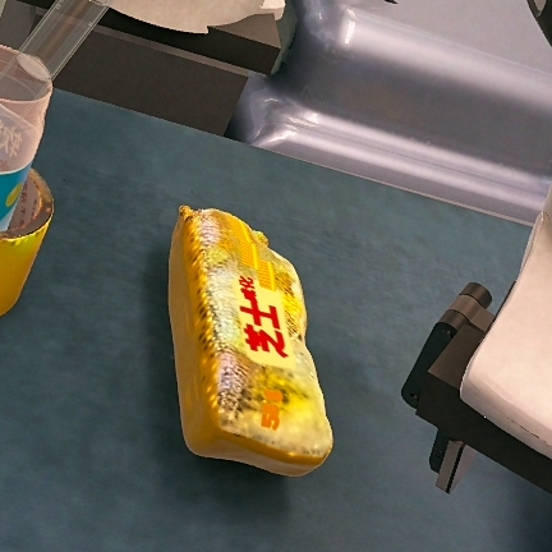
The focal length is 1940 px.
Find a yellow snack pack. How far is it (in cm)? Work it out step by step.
Location: (220, 331)
Endpoints: (174, 348), (305, 333)
Apparent span = sqrt((305 - 174)^2 + (348 - 333)^2) = 132 px
Actual span ≈ 6.4 cm
Distance from the camera = focal length * actual span / apparent span = 1940 * 6.4 / 132 = 94.1 cm
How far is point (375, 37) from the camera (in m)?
1.304
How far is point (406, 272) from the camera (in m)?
1.118
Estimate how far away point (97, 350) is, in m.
0.939
